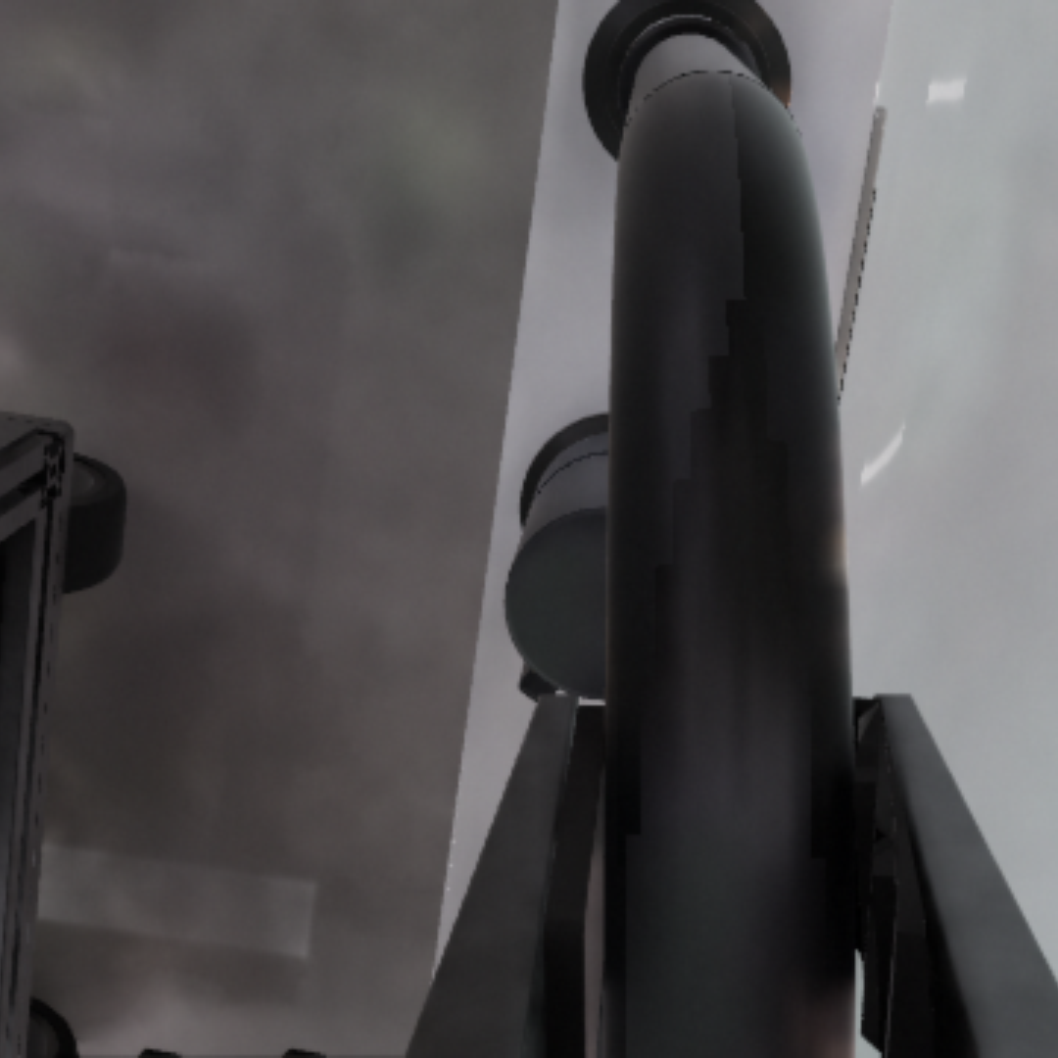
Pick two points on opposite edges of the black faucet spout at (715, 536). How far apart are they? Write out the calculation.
Real span ~ 2.2 cm
Edges: (605, 536), (845, 536)
Span in pixels = 845 - 605 = 240 px
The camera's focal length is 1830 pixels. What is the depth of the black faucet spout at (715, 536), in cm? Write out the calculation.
Depth = focal length * real span / span in pixels = 1830 * 2.2 / 240 = 16.8 cm
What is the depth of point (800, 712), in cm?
16.0
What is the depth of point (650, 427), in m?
0.171
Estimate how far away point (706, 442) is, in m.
0.168
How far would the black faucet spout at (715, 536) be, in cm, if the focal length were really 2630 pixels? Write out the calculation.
Depth = focal length * real span / span in pixels = 2630 * 2.2 / 240 = 24.1 cm
